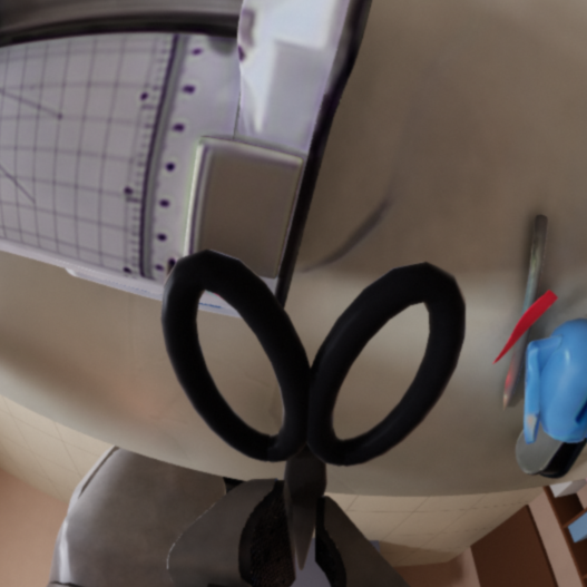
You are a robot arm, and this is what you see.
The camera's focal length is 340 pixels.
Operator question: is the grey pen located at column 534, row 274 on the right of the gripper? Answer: Yes.
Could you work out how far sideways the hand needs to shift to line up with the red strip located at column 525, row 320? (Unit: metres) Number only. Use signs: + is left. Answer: -0.122
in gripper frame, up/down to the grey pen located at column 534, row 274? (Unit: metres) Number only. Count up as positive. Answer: +0.054
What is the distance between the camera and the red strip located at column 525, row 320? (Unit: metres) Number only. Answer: 0.171
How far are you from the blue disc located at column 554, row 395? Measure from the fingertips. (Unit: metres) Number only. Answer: 0.149
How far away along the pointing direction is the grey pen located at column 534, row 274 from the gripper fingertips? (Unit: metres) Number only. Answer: 0.082
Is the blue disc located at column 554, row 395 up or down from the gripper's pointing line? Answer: down
